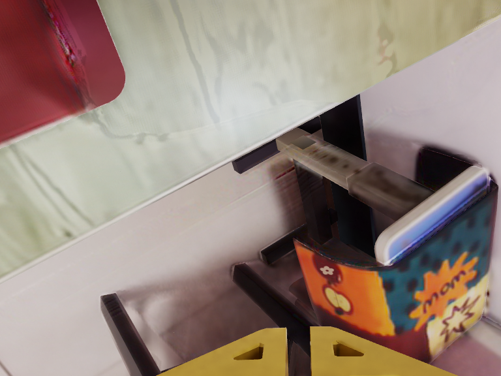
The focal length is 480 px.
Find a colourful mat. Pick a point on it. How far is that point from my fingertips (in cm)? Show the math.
Where the fingertips would meet: pixel (299, 342), depth ≈ 9.2 cm
Colourful mat: pixel (432, 286), depth ≈ 75.8 cm
Forward = object depth - fingertip depth = 75.8 - 9.2 = 66.6 cm
Right of the fingertips ≈ 24.0 cm
Down from the fingertips ≈ 12.8 cm
Total distance = √(forward² + right² + down²) = √(66.6² + 24.0² + 12.8²) = 71.9 cm
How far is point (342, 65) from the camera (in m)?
0.418
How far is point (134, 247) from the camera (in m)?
0.928
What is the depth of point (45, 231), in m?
0.320
